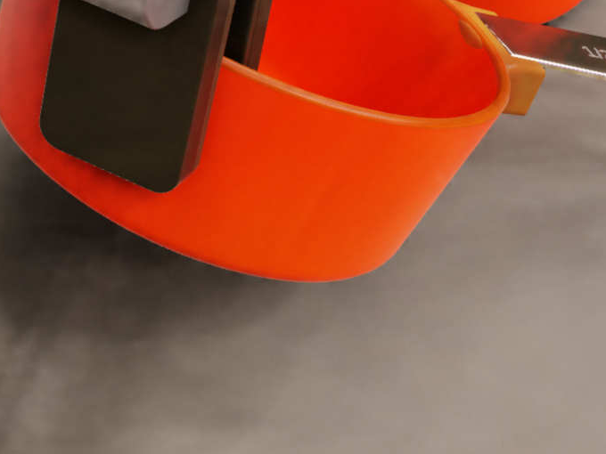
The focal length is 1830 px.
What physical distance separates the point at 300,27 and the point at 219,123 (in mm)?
73

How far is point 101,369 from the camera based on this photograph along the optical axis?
0.971 feet

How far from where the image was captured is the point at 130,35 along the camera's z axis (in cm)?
23.7

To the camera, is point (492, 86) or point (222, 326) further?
point (222, 326)

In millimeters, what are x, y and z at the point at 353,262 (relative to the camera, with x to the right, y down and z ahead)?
(7, 5, 270)

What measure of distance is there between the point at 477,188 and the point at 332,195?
0.288ft

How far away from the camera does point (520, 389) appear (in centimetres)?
30.3

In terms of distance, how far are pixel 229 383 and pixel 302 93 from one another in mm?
70

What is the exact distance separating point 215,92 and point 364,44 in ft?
0.238

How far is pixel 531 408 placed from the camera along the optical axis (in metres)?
0.300

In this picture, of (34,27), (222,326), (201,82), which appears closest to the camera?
(201,82)

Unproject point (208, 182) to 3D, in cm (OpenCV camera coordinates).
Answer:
(-1.3, -0.6, 25.2)

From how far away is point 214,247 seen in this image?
25.8 centimetres

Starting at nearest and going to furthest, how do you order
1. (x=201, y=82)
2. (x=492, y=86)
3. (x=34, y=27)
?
(x=201, y=82) → (x=34, y=27) → (x=492, y=86)

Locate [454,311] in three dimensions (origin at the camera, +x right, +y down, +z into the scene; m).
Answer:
(0.026, 0.015, 0.314)

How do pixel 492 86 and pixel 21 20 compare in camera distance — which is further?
pixel 492 86

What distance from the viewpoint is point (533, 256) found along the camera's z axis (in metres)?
0.326

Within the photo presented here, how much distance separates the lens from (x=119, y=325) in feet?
0.996

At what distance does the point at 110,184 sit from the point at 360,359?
66mm

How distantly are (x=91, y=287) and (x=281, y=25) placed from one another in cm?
5.6

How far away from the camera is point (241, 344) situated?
0.303 meters

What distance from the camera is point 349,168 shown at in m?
0.253

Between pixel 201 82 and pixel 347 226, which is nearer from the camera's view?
pixel 201 82
